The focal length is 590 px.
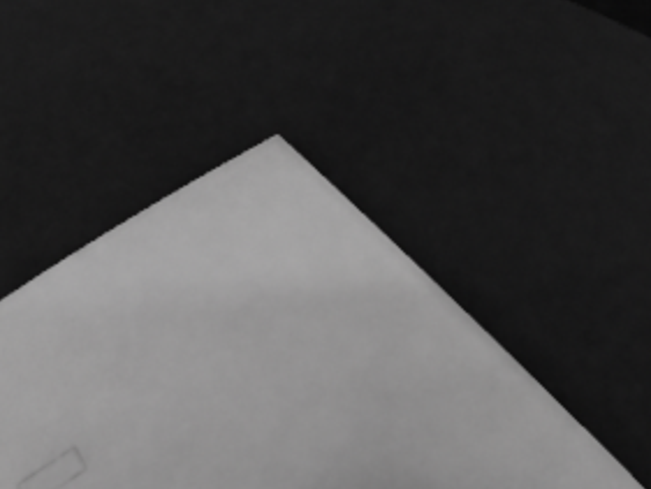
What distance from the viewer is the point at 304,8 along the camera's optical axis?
0.833ft

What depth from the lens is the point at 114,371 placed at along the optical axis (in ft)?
0.482

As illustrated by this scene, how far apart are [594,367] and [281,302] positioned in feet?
0.288

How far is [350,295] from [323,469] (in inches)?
1.89

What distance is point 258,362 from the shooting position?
148mm

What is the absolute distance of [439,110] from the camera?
210 millimetres

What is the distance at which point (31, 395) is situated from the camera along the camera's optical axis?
0.143 m

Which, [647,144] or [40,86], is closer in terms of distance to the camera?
[647,144]

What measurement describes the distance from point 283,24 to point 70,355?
0.167 metres

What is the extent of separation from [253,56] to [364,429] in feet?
0.523

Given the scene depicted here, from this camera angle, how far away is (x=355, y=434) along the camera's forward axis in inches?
5.34

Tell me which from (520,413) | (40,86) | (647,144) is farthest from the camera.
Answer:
(40,86)

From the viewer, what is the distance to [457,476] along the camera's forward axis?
128 millimetres

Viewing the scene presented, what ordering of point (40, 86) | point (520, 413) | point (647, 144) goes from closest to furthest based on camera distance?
point (520, 413) → point (647, 144) → point (40, 86)

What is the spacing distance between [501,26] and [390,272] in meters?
0.145

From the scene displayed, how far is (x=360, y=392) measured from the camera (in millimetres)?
142

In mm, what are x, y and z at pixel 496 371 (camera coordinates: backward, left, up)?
(-143, -43, -32)

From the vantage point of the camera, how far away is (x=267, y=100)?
21.6 cm

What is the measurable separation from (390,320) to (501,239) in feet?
0.156

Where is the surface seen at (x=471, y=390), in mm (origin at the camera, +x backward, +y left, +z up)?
(-141, -36, -36)

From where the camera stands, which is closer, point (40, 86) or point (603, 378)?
point (603, 378)

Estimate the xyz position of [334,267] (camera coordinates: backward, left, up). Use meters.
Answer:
(-0.164, -0.003, -0.006)
